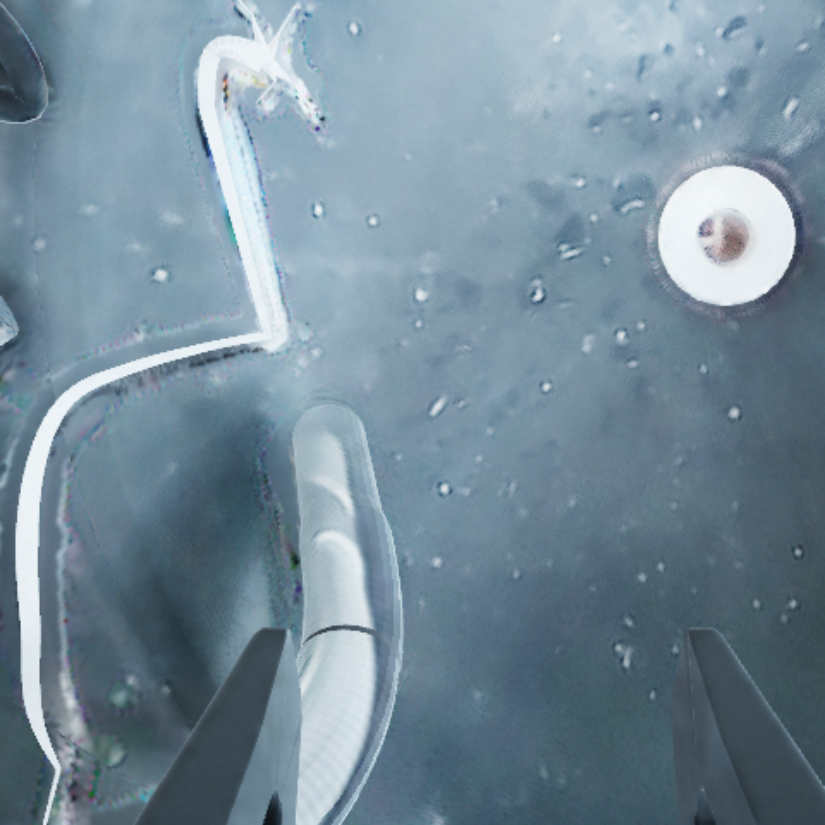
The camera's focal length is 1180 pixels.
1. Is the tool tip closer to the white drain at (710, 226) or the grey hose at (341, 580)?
grey hose
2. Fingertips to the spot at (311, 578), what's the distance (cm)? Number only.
18.8
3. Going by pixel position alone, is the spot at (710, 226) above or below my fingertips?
above
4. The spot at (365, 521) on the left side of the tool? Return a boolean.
true
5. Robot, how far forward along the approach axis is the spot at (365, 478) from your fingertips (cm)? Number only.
16.2
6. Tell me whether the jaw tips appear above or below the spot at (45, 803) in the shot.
above
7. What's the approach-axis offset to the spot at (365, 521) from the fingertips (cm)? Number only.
14.0
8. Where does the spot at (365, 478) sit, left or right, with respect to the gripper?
left
